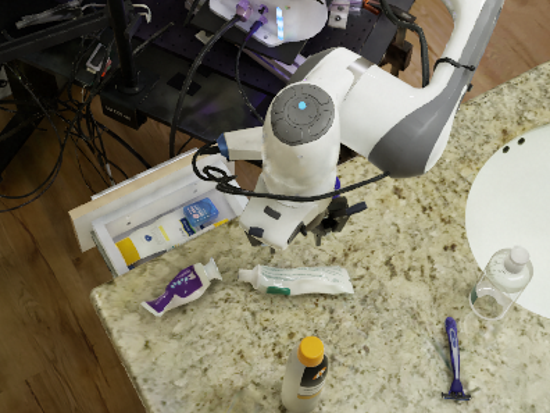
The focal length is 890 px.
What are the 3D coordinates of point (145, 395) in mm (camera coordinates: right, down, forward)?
(-180, 262, 1238)

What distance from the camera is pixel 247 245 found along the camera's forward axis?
1357 mm

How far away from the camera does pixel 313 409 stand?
1.232 meters

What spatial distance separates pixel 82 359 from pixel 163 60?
818mm

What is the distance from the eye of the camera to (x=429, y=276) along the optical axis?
135.0 cm

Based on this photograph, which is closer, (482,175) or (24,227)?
(482,175)

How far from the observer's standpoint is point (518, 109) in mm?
1508

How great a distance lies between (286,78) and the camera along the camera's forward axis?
1621mm

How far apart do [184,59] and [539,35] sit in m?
1.400

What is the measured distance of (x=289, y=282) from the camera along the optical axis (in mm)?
1299

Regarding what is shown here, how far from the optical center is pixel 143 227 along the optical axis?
1.503 metres

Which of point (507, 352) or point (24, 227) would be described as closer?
point (507, 352)

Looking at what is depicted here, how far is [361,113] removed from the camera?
0.988m

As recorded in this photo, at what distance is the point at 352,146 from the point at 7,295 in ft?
4.628

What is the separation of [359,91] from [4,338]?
4.690ft

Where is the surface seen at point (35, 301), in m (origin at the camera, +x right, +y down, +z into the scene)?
(-0.592, 0.234, 2.178)
